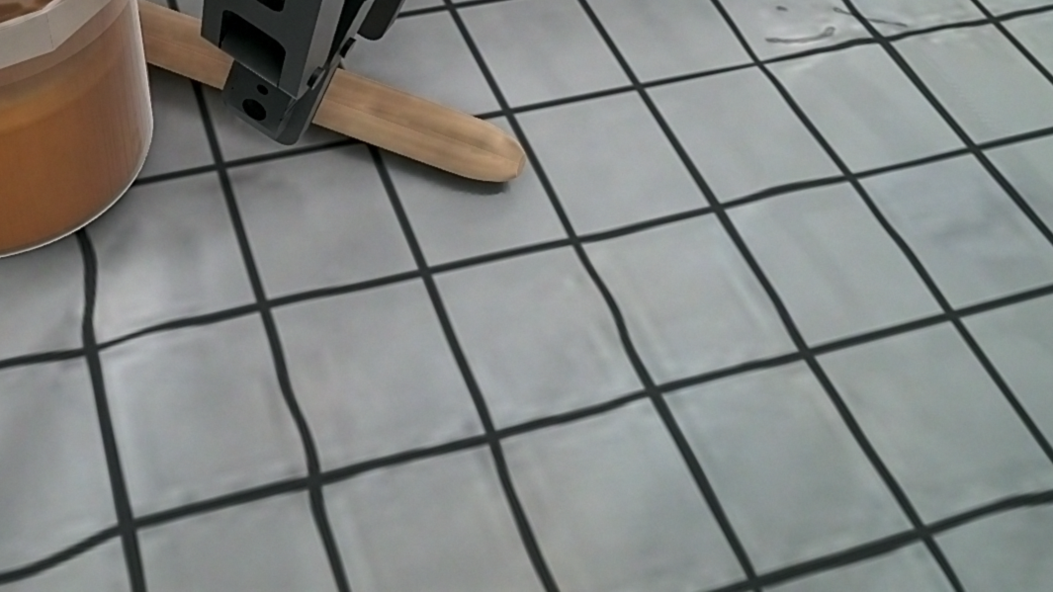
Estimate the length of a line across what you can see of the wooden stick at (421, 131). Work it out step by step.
True size ≈ 1.5 cm
Edges: (412, 158), (433, 101)
Apparent size = √((433 - 412)² + (158 - 101)²) = 61 px
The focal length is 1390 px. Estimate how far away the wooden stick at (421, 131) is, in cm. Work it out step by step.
Distance = focal length · true size / apparent size = 1390 · 1.5 / 61 = 34.2 cm
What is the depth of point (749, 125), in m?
0.373
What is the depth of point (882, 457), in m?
0.297
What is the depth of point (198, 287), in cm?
32.2
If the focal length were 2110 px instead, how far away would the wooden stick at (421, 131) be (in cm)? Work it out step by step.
Distance = focal length · true size / apparent size = 2110 · 1.5 / 61 = 51.9 cm
